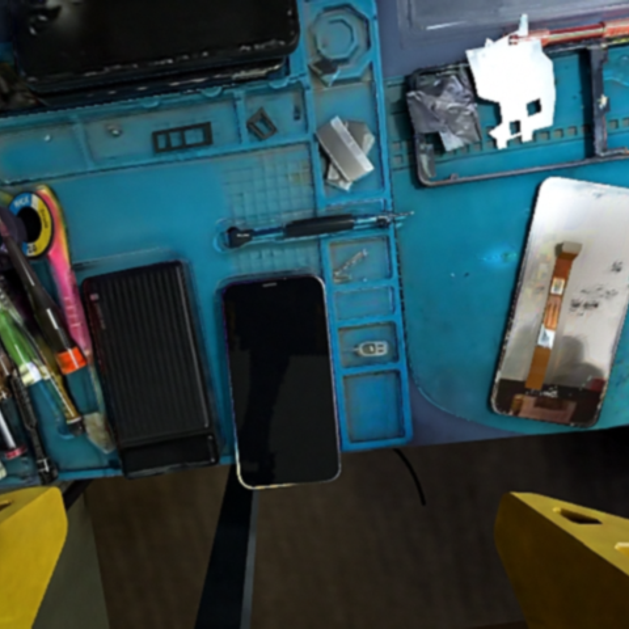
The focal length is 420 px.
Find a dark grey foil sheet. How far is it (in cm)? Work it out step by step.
Position in the image: (450, 105)
Opposite edges: (434, 73), (453, 149)
Span in pixels = sqrt((453 - 434)^2 + (149 - 73)^2) = 78 px
Actual span ≈ 4.7 cm
Distance from the camera = focal length * actual span / span in pixels = 420 * 4.7 / 78 = 25.3 cm
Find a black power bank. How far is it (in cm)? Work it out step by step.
Position in the image: (178, 409)
Opposite edges: (133, 267), (176, 472)
Span in pixels = sqrt((176 - 133)^2 + (472 - 267)^2) = 209 px
Actual span ≈ 13.2 cm
Distance from the camera = focal length * actual span / span in pixels = 420 * 13.2 / 209 = 26.5 cm
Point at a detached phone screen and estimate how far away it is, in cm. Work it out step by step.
Position in the image: (565, 278)
Opposite edges: (544, 421), (599, 183)
Span in pixels = sqrt((599 - 544)^2 + (421 - 183)^2) = 244 px
Actual span ≈ 15.6 cm
Distance from the camera = focal length * actual span / span in pixels = 420 * 15.6 / 244 = 26.9 cm
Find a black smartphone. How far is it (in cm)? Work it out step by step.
Position in the image: (285, 399)
Opposite edges: (271, 277), (290, 484)
Span in pixels = sqrt((290 - 271)^2 + (484 - 277)^2) = 208 px
Actual span ≈ 14.0 cm
Distance from the camera = focal length * actual span / span in pixels = 420 * 14.0 / 208 = 28.3 cm
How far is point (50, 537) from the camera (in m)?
0.088
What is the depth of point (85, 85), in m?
0.247
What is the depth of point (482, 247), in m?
0.270
